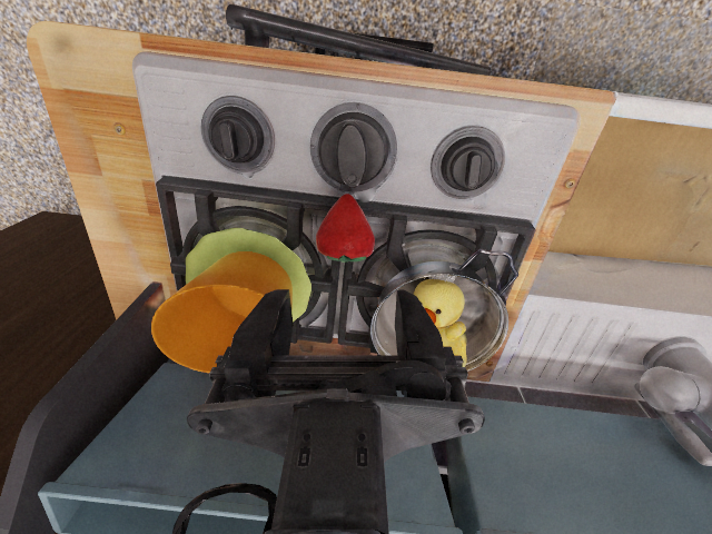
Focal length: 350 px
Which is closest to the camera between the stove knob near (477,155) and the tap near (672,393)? I'd say the stove knob.
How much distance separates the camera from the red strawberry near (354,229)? I'd say 22.3 cm.
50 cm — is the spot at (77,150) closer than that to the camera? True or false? true
